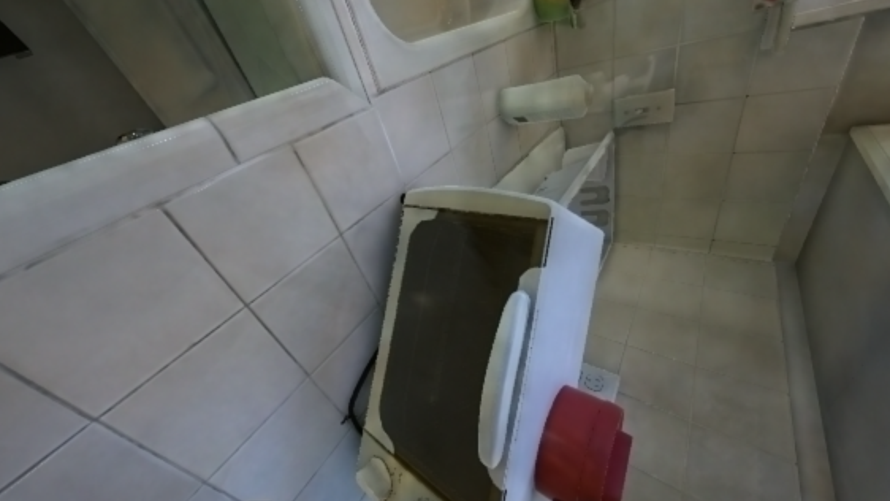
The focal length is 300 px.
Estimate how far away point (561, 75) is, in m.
0.726
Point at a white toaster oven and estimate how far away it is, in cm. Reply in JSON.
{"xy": [477, 346], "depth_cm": 28.5}
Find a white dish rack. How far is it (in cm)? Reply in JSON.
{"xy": [588, 172], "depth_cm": 58.5}
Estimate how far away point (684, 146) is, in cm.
66.3
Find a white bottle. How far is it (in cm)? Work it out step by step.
Pixel: (551, 97)
Endpoints: (542, 82), (550, 120)
Apparent size = sqrt((550 - 542)**2 + (120 - 82)**2) = 39 px
Real size ~ 6.6 cm
Distance = focal length * real size / apparent size = 300 * 6.6 / 39 = 50.8 cm
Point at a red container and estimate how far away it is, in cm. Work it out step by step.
Pixel: (591, 451)
Endpoints: (538, 444), (628, 461)
Apparent size = sqrt((628 - 538)**2 + (461 - 444)**2) = 92 px
Real size ~ 9.3 cm
Distance = focal length * real size / apparent size = 300 * 9.3 / 92 = 30.3 cm
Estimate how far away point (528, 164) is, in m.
0.661
